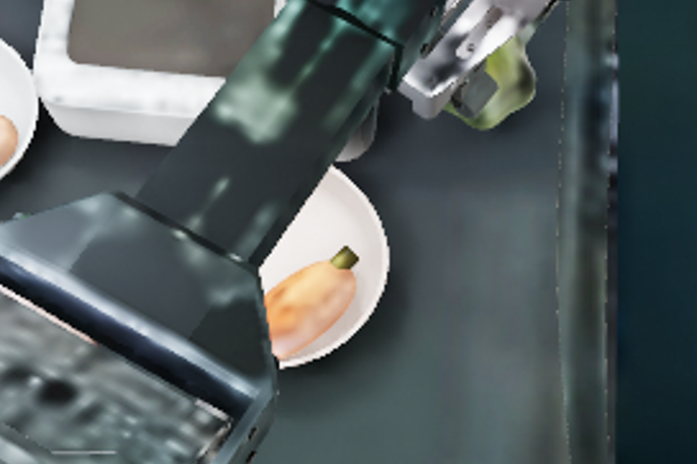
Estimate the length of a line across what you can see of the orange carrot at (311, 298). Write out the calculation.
Real size ≈ 3.5 cm
Endpoints: (293, 271), (331, 327)
Apparent size = sqrt((331 - 293)^2 + (327 - 271)^2) = 68 px
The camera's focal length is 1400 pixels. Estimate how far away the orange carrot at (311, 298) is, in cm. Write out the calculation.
Distance = focal length * real size / apparent size = 1400 * 3.5 / 68 = 72.1 cm
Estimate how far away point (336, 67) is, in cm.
45.7
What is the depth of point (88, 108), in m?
0.742
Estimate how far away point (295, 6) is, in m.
0.467
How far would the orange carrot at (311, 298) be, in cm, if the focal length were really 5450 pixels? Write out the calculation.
Distance = focal length * real size / apparent size = 5450 * 3.5 / 68 = 280.5 cm
